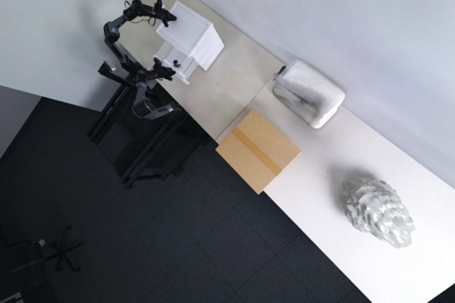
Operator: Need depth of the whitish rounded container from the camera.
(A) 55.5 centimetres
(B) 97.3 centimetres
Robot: (B) 97.3 centimetres
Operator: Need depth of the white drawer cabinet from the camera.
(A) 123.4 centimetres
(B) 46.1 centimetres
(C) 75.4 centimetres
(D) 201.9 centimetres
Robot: (A) 123.4 centimetres
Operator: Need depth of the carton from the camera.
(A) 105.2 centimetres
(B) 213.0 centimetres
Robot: (A) 105.2 centimetres
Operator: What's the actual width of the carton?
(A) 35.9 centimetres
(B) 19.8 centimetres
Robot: (A) 35.9 centimetres
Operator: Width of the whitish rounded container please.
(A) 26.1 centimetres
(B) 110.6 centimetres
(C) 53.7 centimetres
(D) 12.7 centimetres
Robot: (A) 26.1 centimetres
